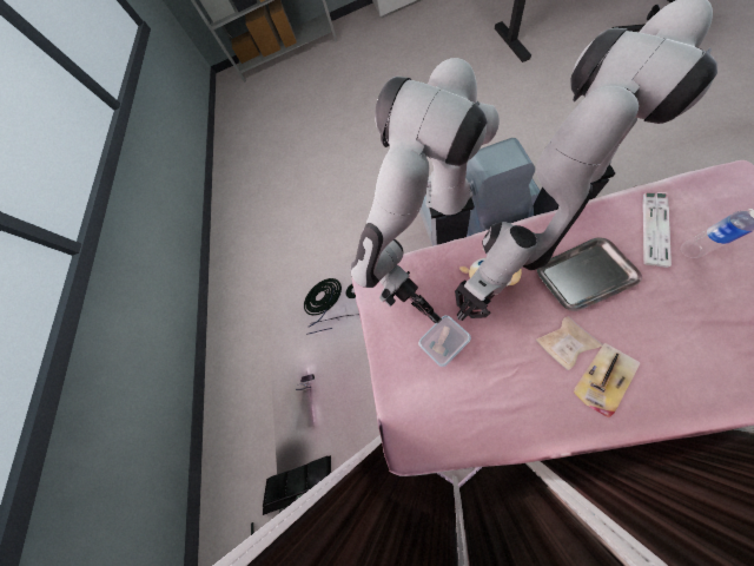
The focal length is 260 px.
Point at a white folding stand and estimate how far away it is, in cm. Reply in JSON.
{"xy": [654, 204], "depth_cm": 88.8}
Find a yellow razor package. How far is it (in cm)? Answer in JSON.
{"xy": [614, 375], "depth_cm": 75.5}
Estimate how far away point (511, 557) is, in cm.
60.8
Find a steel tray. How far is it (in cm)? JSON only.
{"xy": [590, 283], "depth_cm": 85.5}
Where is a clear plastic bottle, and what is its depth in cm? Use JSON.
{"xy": [742, 224], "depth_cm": 66.6}
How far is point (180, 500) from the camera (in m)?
1.495
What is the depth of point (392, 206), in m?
0.551
